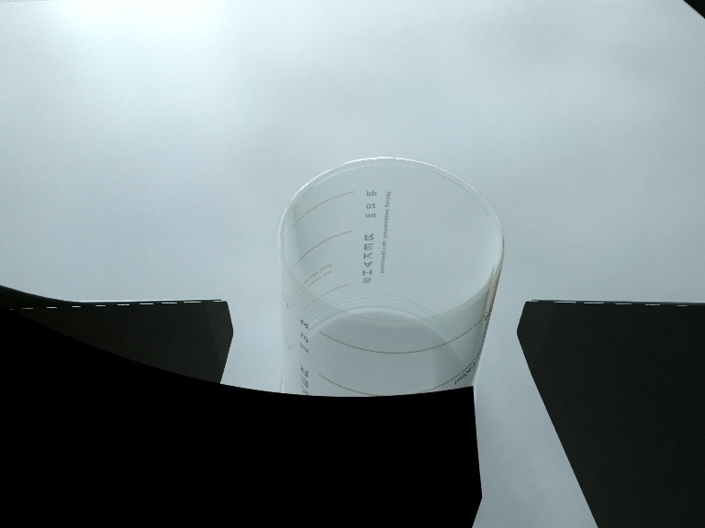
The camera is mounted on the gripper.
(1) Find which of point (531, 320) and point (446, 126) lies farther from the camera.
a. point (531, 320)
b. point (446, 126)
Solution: b. point (446, 126)
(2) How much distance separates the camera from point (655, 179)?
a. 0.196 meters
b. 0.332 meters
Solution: b. 0.332 meters
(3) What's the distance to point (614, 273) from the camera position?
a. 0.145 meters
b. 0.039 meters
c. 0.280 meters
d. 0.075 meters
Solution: c. 0.280 meters
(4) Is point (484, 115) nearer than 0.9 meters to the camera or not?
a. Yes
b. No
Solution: a. Yes
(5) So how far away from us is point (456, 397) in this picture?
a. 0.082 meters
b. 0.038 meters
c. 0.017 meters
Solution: c. 0.017 meters
